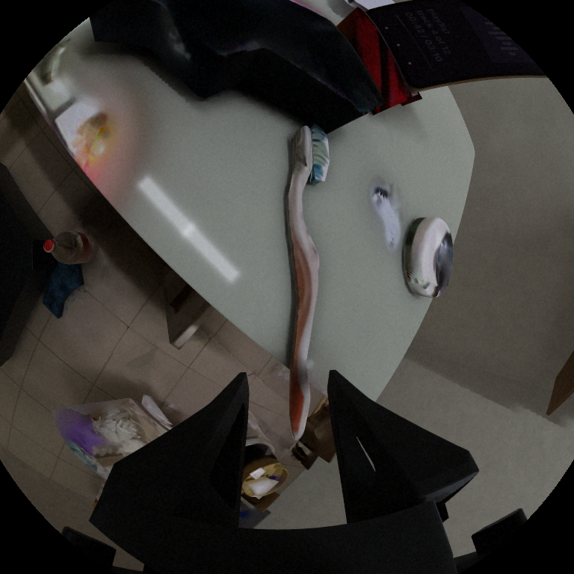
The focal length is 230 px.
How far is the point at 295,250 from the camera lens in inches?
4.34

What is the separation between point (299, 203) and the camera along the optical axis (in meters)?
0.108

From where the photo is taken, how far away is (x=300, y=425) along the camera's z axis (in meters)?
0.124

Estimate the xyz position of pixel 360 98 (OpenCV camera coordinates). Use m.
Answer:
(0.036, -0.092, 0.082)

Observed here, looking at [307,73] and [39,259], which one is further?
[39,259]

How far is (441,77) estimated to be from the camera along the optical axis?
8.6cm

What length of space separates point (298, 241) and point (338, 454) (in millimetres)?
101

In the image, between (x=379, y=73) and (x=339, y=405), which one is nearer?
(x=339, y=405)

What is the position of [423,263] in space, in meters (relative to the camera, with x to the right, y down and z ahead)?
(0.104, -0.018, 0.154)

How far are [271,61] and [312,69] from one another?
0.018m

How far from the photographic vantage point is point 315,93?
0.264ft

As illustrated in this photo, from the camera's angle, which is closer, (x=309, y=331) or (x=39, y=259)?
(x=309, y=331)

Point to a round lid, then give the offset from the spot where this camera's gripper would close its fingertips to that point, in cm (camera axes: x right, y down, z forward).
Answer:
(433, 241), offset (11.4, -8.2, 4.8)

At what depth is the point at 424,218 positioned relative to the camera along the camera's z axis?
0.542ft

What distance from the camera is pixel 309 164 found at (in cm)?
10.7

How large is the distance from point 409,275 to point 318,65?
0.523ft

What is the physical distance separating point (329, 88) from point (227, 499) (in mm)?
177

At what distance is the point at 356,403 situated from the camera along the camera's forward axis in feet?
0.223
